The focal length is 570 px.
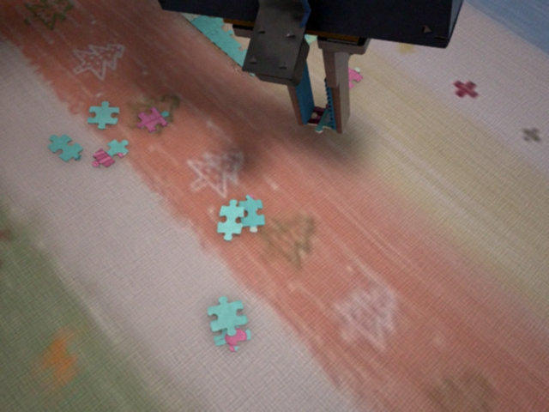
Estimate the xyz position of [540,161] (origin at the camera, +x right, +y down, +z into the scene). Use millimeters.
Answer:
(192, -32, 409)

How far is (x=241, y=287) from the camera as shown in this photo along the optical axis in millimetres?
343

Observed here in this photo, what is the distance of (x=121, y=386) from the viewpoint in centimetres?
30.8

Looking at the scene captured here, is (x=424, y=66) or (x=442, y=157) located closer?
(x=442, y=157)

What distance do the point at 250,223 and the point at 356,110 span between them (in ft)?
0.421

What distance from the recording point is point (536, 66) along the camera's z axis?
0.462 metres

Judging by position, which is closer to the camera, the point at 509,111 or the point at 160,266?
the point at 160,266

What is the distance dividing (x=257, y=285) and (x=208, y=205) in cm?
6.5

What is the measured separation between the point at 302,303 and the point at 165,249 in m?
0.091

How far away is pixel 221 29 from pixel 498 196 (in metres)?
0.251

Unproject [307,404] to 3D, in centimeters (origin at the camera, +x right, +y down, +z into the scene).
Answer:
(1.8, 10.8, 30.8)

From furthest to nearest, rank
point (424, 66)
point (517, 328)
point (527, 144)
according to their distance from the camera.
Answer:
point (424, 66) → point (527, 144) → point (517, 328)

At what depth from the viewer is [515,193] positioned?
0.392 m

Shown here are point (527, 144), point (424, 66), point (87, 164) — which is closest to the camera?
point (87, 164)

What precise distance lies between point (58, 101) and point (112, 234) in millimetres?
122

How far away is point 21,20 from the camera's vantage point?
1.496 feet

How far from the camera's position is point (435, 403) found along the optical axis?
312 mm

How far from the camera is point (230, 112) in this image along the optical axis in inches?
16.40

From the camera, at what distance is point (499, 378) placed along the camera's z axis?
322 mm

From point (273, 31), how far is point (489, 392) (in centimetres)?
22.9

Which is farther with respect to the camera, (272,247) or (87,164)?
(87,164)

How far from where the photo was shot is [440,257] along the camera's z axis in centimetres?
36.2

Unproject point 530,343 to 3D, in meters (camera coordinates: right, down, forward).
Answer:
(0.151, 0.081, 0.334)
